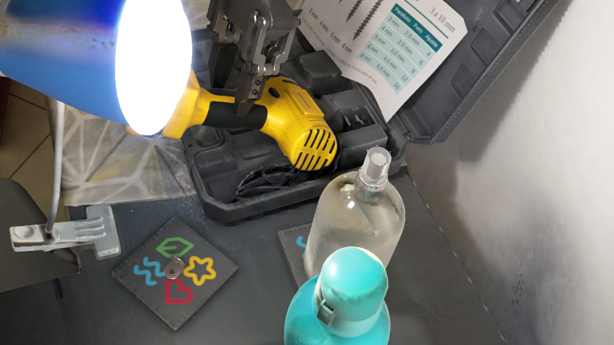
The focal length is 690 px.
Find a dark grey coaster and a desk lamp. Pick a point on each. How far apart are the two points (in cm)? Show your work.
Dark grey coaster: pixel (150, 291), depth: about 63.9 cm
Desk lamp: pixel (117, 38), depth: about 36.2 cm
Gap in the image plane: about 20.9 cm
Depth gap = 63.9 - 36.2 = 27.7 cm
Distance = sqrt(gap in the image plane^2 + depth gap^2) = sqrt(20.9^2 + 27.7^2) = 34.7 cm
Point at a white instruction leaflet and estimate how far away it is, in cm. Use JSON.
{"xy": [381, 38], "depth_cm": 77.9}
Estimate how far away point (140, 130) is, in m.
0.391
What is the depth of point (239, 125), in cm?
64.7
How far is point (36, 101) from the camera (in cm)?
176.2
